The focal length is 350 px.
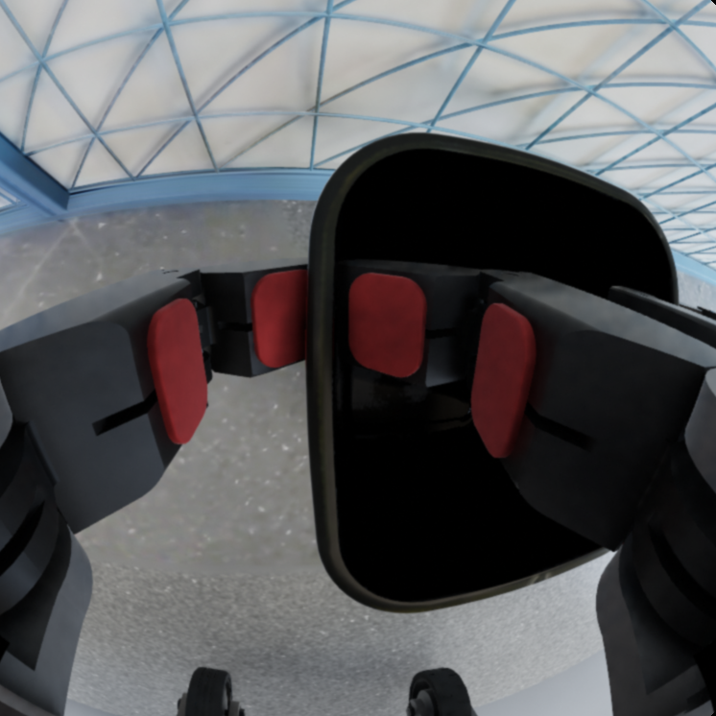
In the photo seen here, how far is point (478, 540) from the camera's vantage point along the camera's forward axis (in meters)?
0.182

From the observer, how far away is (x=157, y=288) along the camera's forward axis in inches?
3.01

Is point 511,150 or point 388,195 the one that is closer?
point 511,150

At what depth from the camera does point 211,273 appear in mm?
110

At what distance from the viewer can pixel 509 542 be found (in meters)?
0.176

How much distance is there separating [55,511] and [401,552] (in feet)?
0.577

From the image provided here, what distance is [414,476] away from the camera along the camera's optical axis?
0.275 m

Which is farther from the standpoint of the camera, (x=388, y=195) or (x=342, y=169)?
(x=388, y=195)

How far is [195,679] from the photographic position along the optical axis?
0.275 meters

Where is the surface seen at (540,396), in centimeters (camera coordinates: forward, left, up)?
(6.0, -3.5, -0.7)

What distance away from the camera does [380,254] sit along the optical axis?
278 millimetres

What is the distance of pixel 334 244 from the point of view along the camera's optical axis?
0.393ft

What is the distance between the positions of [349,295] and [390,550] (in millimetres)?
142

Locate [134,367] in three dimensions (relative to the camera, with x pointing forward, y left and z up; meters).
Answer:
(0.059, 0.044, -0.002)

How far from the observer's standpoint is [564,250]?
0.725 feet

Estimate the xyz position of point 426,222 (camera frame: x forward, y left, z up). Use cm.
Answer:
(20.4, -4.3, 8.5)

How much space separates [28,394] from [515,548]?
224 millimetres

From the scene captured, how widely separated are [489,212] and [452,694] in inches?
21.89

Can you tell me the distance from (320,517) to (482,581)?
9.7cm

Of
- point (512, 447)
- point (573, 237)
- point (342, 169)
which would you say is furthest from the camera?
point (573, 237)

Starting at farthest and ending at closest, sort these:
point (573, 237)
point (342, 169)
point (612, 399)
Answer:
point (573, 237) → point (342, 169) → point (612, 399)

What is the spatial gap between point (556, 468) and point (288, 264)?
10.8 cm

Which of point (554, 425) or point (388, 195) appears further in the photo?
point (388, 195)
